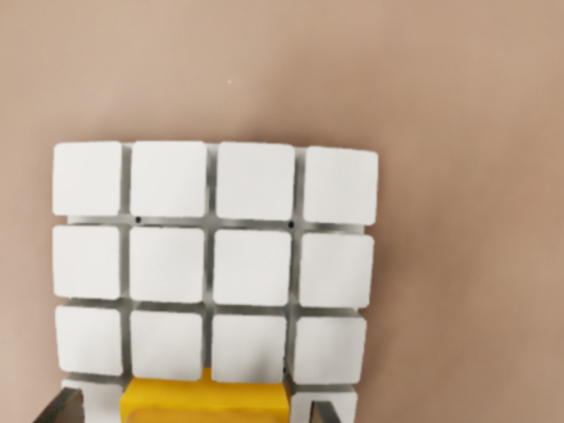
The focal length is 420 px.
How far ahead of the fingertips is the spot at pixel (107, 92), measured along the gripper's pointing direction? 1 inch.
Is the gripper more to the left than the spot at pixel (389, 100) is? Yes.
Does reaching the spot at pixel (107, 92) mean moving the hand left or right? Left.
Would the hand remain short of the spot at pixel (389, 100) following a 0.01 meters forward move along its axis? Yes.
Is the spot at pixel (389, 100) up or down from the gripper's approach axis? It's up in the gripper's frame.
